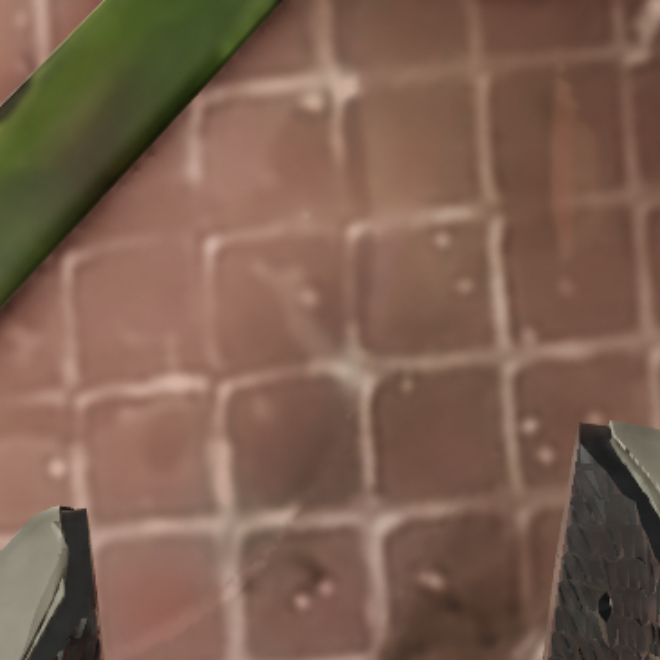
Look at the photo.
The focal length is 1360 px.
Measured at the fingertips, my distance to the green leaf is 0.10 m.
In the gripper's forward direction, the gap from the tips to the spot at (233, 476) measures 0.07 m.
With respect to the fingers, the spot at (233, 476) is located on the left.
